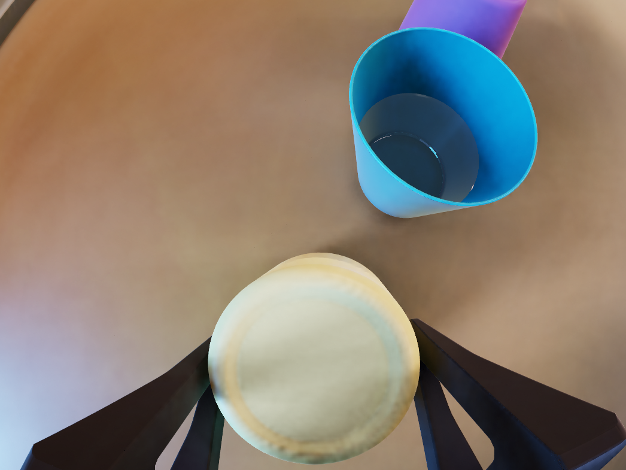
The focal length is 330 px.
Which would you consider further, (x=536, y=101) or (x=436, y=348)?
(x=536, y=101)

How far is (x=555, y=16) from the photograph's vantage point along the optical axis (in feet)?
0.70

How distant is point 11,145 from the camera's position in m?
0.21

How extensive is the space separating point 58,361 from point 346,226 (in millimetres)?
231

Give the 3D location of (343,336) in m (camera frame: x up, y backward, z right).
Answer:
(-0.024, -0.077, 0.008)

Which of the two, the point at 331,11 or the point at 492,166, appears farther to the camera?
the point at 331,11

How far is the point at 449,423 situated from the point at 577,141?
0.24 m

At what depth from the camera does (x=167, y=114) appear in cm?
20.3

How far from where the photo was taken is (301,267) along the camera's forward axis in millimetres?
81

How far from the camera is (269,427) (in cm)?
7.4

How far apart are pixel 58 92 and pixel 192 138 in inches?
6.37

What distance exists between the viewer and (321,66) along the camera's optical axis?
20.4cm

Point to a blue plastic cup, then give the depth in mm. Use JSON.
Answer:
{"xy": [423, 120], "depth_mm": 154}

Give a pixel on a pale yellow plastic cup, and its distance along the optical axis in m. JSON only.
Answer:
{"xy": [355, 355], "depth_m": 0.076}

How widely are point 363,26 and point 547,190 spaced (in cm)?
17.9

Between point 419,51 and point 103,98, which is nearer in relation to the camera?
point 419,51

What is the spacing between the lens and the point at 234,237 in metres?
0.19

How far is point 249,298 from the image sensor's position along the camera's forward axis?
0.257 feet

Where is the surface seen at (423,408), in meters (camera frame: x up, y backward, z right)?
(-0.054, -0.089, 0.035)
